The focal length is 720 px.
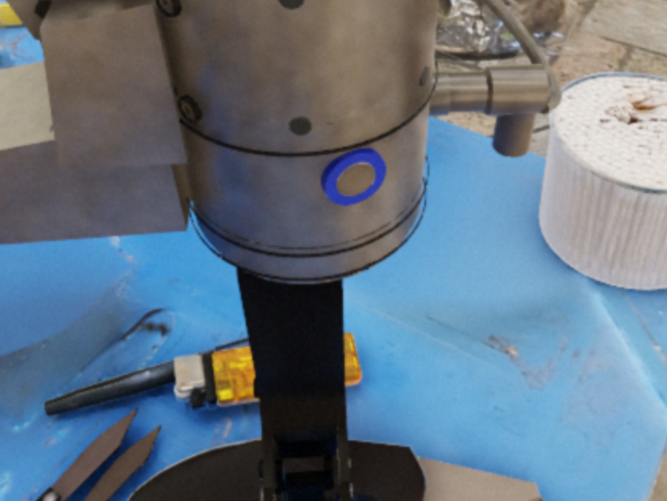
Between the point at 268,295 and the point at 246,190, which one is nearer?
the point at 246,190

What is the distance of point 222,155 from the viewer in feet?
0.46

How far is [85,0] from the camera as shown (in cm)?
12.9

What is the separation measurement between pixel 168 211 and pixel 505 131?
0.08 meters

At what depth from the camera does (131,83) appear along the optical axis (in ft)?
0.44

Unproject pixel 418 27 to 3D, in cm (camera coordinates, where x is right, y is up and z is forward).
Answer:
(1.6, 4.1, 12.8)

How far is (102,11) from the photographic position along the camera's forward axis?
0.12 m

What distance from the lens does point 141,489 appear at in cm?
28.1

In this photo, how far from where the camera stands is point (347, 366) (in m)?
0.33

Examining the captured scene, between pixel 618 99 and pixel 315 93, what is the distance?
0.29m

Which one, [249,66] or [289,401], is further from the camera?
[289,401]

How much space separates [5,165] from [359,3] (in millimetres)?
83

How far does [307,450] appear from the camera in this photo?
0.772 ft

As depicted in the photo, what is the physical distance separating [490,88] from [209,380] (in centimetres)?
20.7

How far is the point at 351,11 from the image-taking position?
115mm

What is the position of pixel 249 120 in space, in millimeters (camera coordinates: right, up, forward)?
(-15, 24, 131)

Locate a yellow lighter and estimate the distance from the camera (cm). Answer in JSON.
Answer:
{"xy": [206, 374], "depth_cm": 32.0}

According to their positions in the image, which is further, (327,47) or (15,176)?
(15,176)
